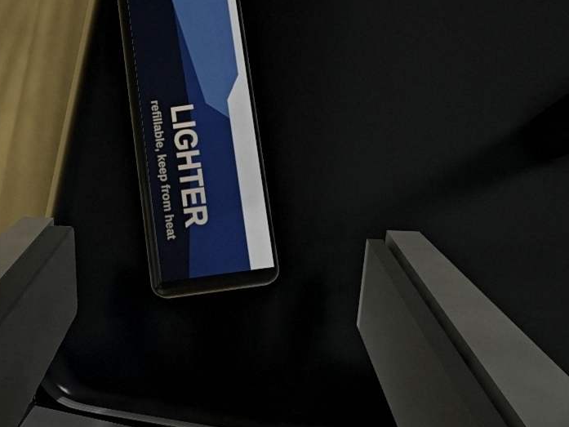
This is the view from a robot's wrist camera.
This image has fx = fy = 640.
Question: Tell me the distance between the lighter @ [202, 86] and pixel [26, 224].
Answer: 43 mm

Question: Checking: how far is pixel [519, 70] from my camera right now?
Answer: 126 mm

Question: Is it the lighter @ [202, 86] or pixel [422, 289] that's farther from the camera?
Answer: the lighter @ [202, 86]

